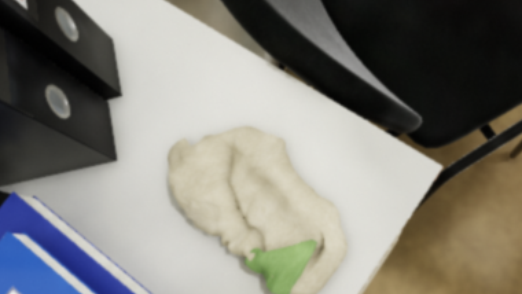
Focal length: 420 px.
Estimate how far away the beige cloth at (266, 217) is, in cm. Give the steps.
Real size ≈ 19.1 cm
Edge pixels: (203, 137), (322, 288)
Apparent size = √((322 - 203)² + (288 - 137)²) = 192 px
Depth = focal length × real size / apparent size = 420 × 19.1 / 192 = 41.8 cm
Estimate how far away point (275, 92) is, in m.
0.438
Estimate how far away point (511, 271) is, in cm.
104.0
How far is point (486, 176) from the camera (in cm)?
109.3
